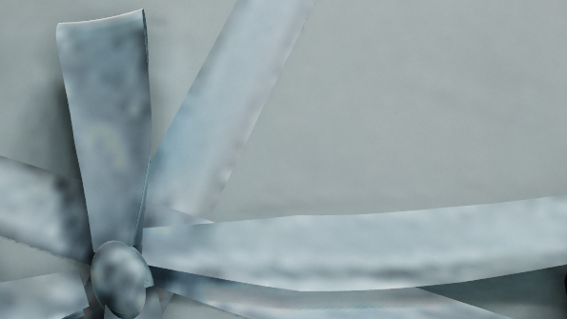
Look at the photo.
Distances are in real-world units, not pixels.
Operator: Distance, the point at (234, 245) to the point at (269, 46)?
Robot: 0.031 m
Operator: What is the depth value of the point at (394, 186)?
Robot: 0.108 m
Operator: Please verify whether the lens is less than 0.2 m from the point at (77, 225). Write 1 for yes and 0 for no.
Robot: 1
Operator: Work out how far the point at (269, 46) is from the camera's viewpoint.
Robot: 0.117 m
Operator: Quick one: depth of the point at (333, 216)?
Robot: 0.105 m
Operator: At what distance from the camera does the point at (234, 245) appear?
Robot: 0.102 m
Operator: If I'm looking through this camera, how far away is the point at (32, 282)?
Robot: 0.096 m
